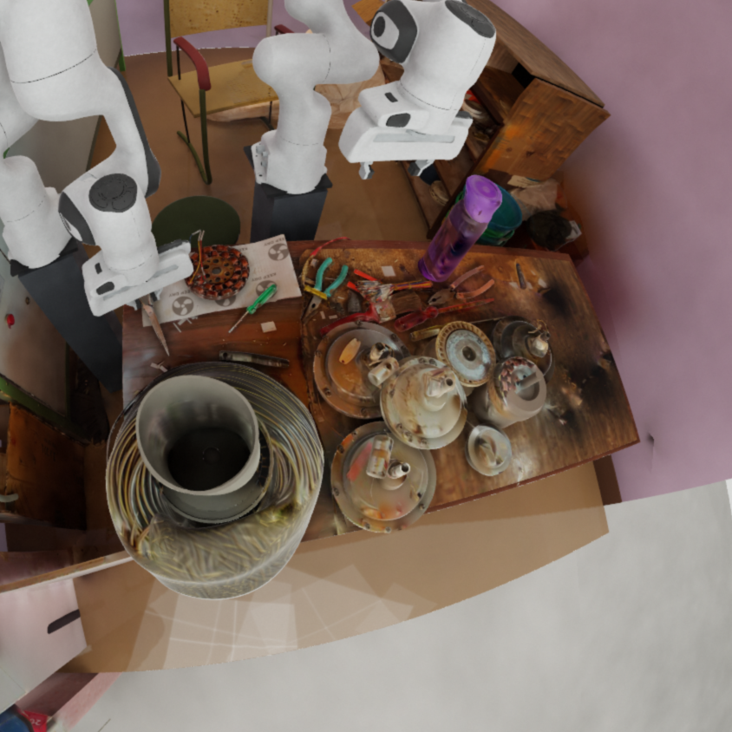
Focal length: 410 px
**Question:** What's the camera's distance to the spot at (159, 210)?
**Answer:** 1.700 m.

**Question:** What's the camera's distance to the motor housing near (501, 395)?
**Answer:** 0.723 m.

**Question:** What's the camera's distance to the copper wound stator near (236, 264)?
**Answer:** 0.777 m.

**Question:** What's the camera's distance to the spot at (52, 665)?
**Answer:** 0.677 m.

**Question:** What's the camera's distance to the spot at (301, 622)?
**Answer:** 1.219 m.

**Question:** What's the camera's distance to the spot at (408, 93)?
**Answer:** 0.435 m.

